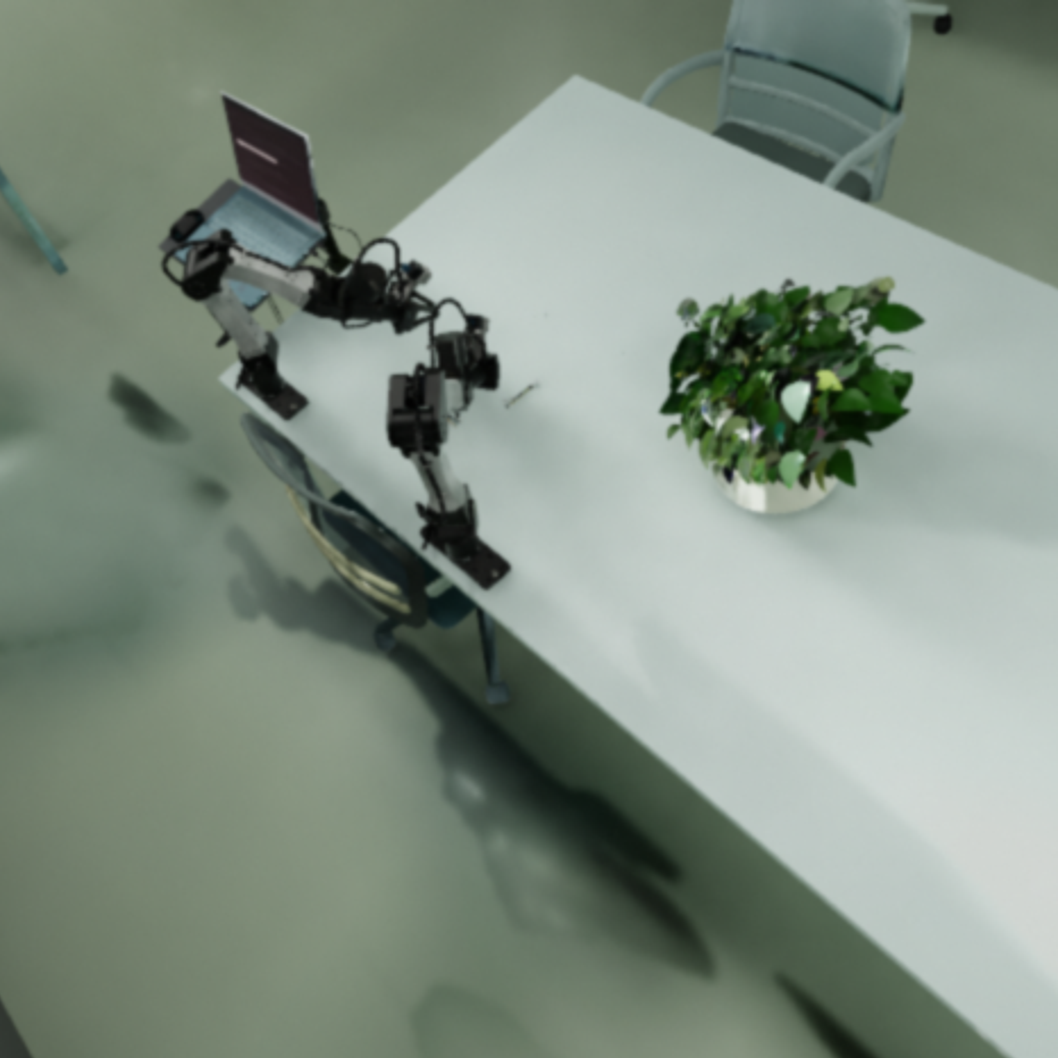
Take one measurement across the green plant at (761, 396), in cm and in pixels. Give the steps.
Actual size ≈ 38.9 cm
Endpoints: (667, 399), (907, 393)
Size in pixels = √((907 − 667)² + (399 − 393)²) = 240 px
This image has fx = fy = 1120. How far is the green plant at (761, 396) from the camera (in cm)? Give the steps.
Distance from the camera = focal length × actual size / size in pixels = 1120 × 38.9 / 240 = 181.5 cm
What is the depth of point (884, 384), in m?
1.791
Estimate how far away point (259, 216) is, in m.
2.641
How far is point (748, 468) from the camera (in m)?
1.839
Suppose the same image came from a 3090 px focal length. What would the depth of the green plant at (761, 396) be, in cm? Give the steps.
Distance from the camera = focal length × actual size / size in pixels = 3090 × 38.9 / 240 = 500.8 cm
